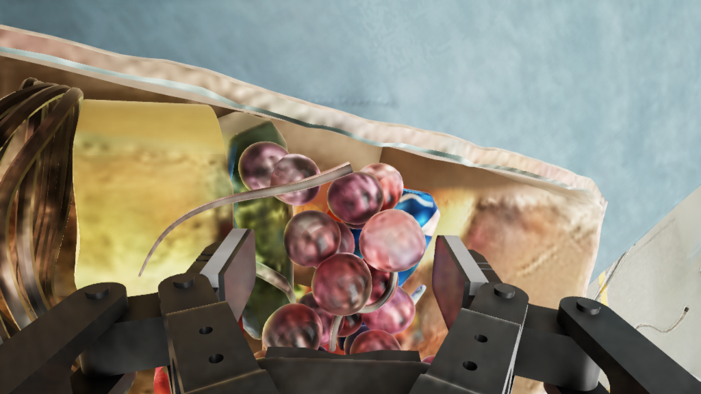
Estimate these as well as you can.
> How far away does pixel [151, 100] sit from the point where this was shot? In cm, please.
21.9 centimeters
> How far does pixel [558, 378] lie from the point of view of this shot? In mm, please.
104 millimeters
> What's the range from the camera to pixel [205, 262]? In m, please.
0.130 meters
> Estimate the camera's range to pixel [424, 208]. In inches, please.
8.4 inches
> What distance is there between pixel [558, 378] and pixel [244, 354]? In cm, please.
7.7 centimeters
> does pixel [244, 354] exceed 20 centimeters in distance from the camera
no
